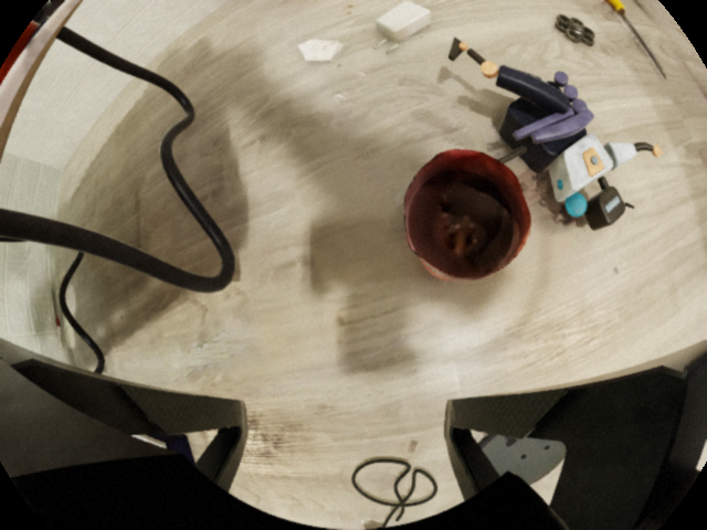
Question: Give the depth of the white charger plug at (410, 16) relative to the camera. Reply in plain English.
Answer: It's 9.1 inches away.

Question: What's the depth of the white paper scrap at (330, 49) in this frame? Reply in plain English.
Answer: Roughly 10.8 inches.

Question: Let me know the depth of the surface at (225, 454). Reply in plain English.
Answer: 2.4 inches from the camera.

Question: Guess how far the red open can at (487, 222) is from the lens. Reply in plain English.
Answer: It's 5.3 inches away.

Question: Estimate the true distance between the red open can at (487, 222) and the white charger plug at (410, 16). Reply in plain English.
Answer: Roughly 11.3 inches in a straight line.

Question: Find the distance between the surface at (446, 410) and the camera. Reply in plain English.
Answer: 3.2 inches, roughly.

Question: Say which is more distant from the camera: the dark ring spinner at (557, 23) or the surface at (521, 95). Reply in plain English.
Answer: The dark ring spinner at (557, 23) lies farther out.

